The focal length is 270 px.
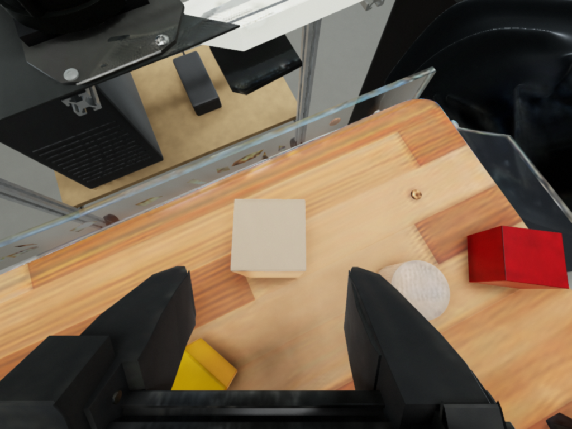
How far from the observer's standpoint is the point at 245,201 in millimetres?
113

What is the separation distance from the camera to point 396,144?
0.618ft

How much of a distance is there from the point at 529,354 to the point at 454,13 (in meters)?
0.294

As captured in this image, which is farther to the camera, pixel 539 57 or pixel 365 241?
pixel 539 57

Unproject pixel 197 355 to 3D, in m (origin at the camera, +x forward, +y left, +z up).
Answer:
(0.131, 0.042, -0.067)

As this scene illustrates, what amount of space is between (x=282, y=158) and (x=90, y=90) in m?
0.186

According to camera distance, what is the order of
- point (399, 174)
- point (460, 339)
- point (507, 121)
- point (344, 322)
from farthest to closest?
point (507, 121) > point (399, 174) > point (460, 339) > point (344, 322)

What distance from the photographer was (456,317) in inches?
6.26

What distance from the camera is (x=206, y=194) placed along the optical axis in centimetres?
17.8

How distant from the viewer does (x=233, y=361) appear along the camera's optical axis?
15.2 centimetres

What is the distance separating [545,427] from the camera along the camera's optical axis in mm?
145

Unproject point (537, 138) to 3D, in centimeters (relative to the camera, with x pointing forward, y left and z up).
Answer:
(26.8, -24.6, 7.5)

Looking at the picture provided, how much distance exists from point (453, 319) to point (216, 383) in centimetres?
13.4

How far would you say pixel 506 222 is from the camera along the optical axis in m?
0.174

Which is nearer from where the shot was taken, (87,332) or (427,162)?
(87,332)

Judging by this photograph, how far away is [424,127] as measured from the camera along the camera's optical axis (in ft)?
0.631

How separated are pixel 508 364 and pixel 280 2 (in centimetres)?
27.7
